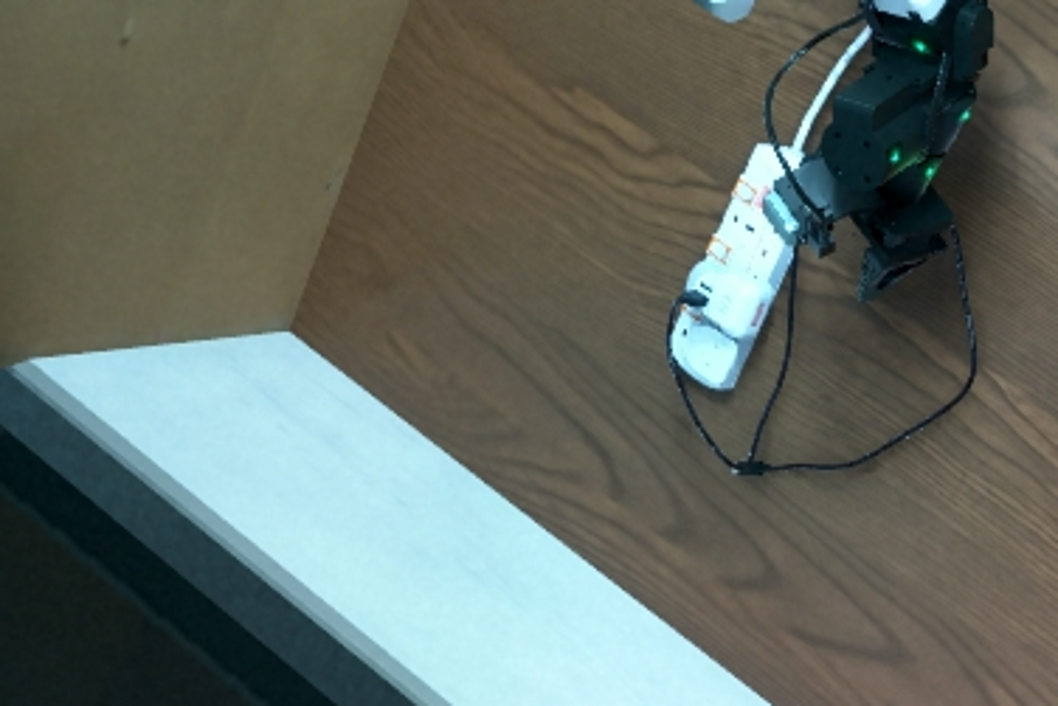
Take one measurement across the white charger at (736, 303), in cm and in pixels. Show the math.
True size ~ 7.2 cm
Edges: (686, 282), (764, 315)
Size in pixels = sqrt((764 - 686)**2 + (315 - 282)**2) = 85 px
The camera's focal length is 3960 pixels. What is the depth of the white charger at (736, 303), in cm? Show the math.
Depth = focal length * true size / size in pixels = 3960 * 7.2 / 85 = 335.4 cm
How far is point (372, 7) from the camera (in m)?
3.418
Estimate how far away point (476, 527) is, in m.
3.342
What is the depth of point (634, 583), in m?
3.349
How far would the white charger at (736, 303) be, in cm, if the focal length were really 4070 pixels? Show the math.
Depth = focal length * true size / size in pixels = 4070 * 7.2 / 85 = 344.8 cm
